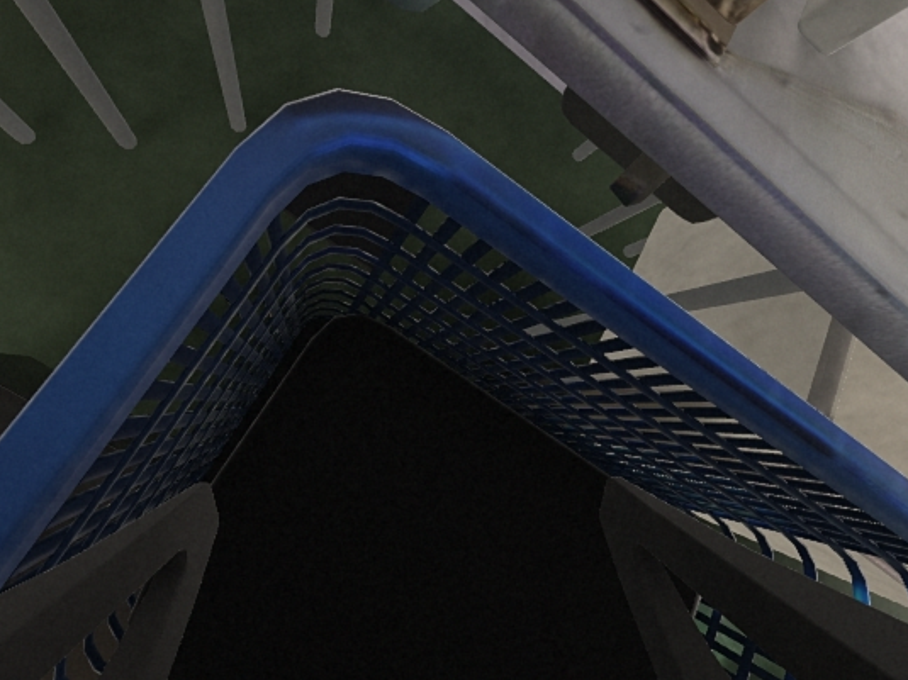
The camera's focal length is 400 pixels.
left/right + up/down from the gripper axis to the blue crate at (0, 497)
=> Left 13.5 cm / down 2.3 cm
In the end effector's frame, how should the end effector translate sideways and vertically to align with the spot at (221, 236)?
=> Left 7.5 cm / up 5.2 cm
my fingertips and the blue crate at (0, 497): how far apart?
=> Around 13.9 cm
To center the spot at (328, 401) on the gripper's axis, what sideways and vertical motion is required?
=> Left 6.8 cm / down 11.5 cm
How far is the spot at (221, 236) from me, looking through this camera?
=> Around 16.3 cm
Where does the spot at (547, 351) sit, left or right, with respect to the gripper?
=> Right
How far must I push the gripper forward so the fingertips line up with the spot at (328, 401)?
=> Around 22.4 cm
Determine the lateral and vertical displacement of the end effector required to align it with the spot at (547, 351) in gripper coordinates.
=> Right 10.7 cm / down 5.3 cm
